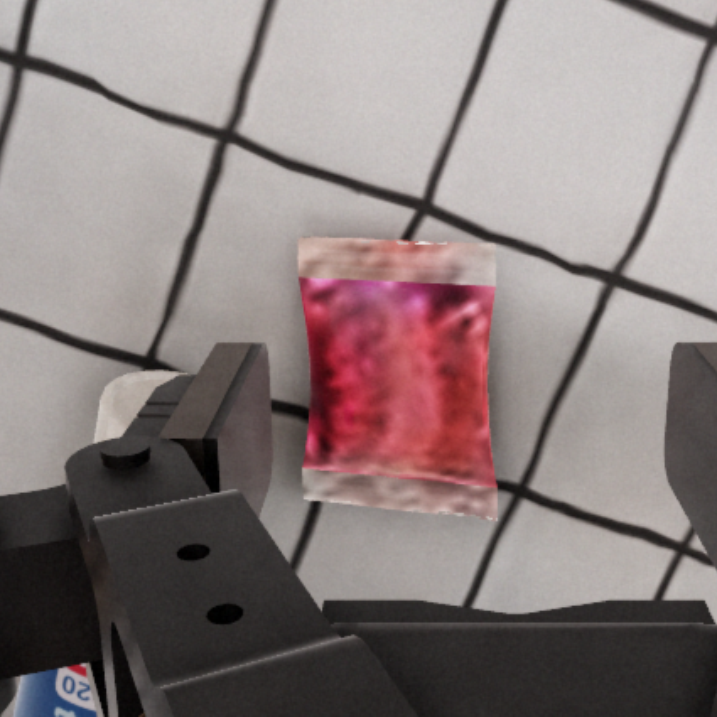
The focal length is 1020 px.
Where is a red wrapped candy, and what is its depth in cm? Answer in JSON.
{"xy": [375, 316], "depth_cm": 18.4}
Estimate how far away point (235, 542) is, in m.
0.078
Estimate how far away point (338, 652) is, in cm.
6.1
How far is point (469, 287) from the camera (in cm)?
18.7
